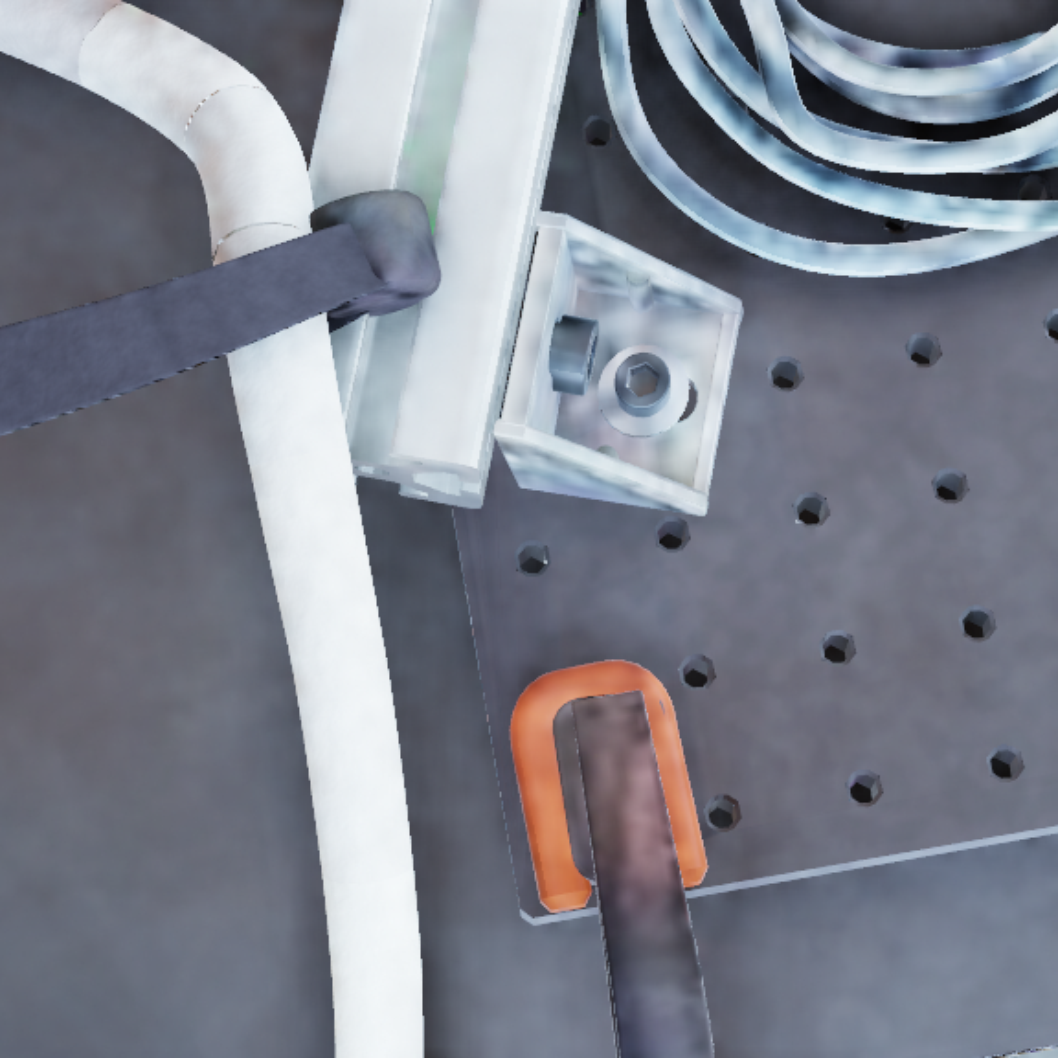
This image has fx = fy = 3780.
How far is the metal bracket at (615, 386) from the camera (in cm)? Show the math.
Physical size ~ 4.4 cm
Edge pixels: (594, 499), (641, 250)
Apparent size = sqrt((641 - 594)**2 + (499 - 250)**2) = 253 px
Distance from the camera = focal length * physical size / apparent size = 3780 * 4.4 / 253 = 65.7 cm
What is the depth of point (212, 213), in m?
0.637
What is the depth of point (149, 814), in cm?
67.9
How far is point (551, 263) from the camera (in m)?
0.644
